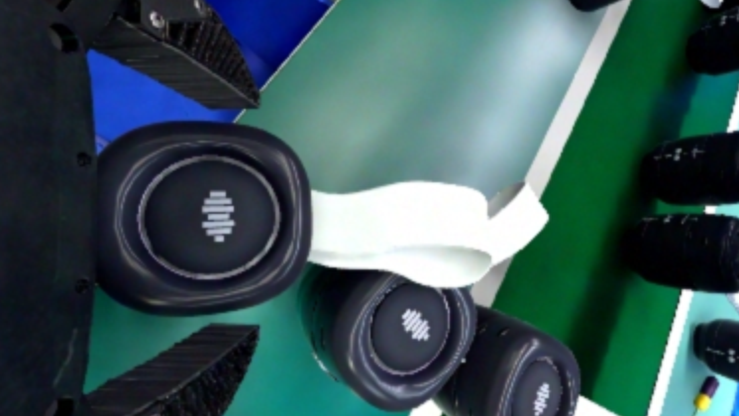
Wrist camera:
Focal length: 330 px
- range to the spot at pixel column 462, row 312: 0.24 m
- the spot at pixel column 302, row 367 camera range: 0.33 m
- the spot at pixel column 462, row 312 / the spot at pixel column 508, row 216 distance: 0.08 m
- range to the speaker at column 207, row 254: 0.18 m
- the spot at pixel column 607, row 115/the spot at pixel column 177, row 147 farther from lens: the spot at pixel column 607, row 115
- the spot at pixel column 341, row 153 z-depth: 0.35 m
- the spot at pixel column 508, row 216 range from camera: 0.24 m
